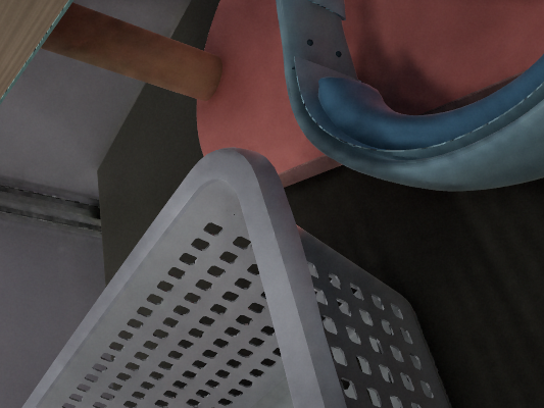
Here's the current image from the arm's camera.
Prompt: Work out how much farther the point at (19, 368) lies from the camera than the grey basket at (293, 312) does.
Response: 41.0 cm

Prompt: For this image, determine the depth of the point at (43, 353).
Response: 61.4 cm

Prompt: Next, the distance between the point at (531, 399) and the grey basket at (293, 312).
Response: 10.5 cm

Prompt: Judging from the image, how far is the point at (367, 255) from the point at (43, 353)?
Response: 40.5 cm

